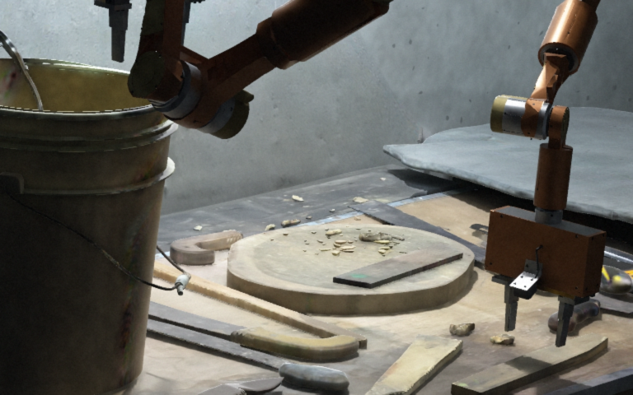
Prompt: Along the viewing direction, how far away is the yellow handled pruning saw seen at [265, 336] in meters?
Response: 3.07

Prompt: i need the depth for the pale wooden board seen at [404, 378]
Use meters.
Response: 2.96

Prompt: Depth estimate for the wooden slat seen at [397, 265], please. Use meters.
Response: 3.37

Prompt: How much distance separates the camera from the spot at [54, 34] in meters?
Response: 3.48

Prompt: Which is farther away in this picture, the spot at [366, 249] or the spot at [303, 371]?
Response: spot at [366, 249]

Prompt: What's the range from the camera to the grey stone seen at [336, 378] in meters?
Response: 2.92

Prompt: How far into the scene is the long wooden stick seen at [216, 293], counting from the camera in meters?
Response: 3.28

